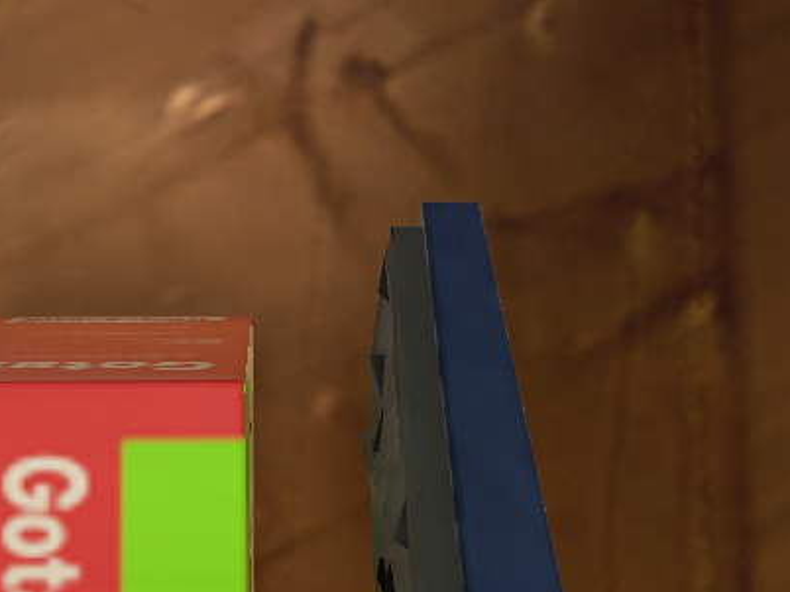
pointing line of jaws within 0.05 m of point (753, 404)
No

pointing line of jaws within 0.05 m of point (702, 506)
No

